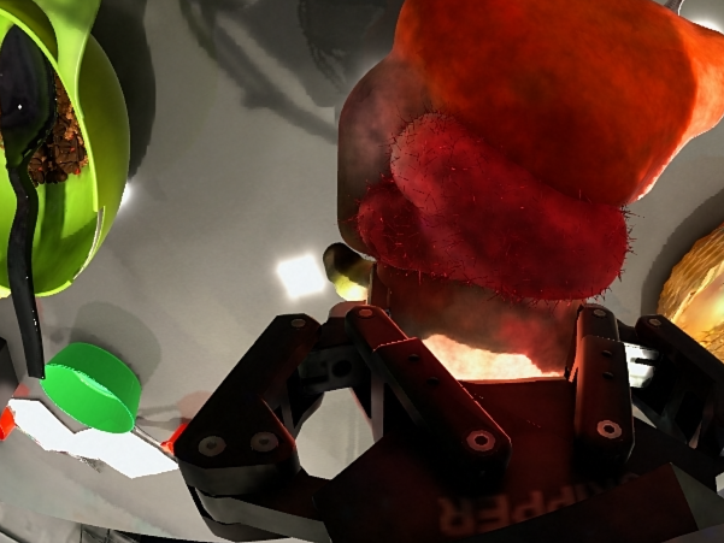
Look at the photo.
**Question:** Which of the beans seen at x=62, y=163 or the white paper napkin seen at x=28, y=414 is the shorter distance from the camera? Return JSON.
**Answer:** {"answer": "beans"}

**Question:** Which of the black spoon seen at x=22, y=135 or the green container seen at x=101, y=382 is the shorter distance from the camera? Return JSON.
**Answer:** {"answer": "black spoon"}

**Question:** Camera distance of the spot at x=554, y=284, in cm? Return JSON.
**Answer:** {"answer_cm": 8.5}

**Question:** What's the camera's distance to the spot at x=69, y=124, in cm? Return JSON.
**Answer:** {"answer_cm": 23.4}

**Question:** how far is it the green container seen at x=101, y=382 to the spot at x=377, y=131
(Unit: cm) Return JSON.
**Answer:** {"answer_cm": 37.8}

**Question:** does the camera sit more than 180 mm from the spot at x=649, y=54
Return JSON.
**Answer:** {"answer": false}

